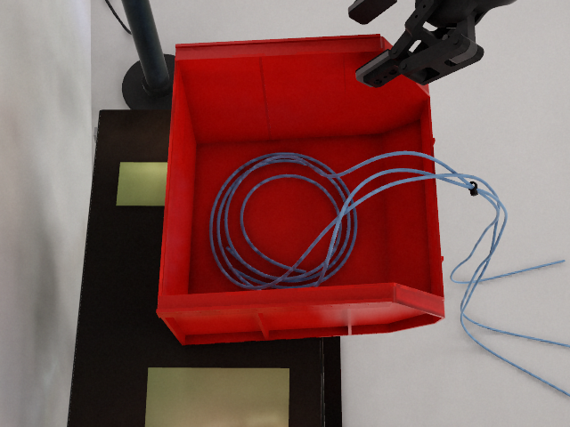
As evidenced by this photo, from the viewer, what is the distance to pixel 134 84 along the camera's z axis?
113.2cm

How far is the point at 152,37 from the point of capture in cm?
100.9

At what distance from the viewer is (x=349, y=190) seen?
73.2cm

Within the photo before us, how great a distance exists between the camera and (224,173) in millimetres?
737

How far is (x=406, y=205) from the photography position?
709 millimetres

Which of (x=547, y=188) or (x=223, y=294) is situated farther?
(x=547, y=188)

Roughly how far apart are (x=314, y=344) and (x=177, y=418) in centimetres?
13.1

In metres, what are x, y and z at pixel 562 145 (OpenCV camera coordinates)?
(0.387, -0.095, 1.094)

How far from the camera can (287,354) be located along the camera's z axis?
2.219 feet

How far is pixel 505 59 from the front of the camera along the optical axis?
3.781ft

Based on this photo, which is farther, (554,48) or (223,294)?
(554,48)

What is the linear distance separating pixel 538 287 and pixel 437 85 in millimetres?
325

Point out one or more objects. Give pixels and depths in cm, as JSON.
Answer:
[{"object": "blue cables", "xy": [267, 156], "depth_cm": 74.1}]

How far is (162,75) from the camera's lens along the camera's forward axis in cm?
108.7

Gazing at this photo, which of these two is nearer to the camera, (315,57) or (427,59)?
(427,59)

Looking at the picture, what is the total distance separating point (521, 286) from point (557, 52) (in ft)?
1.23

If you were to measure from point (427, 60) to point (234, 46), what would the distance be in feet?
0.53

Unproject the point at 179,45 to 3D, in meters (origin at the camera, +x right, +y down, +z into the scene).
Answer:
(-0.085, -0.136, 0.635)
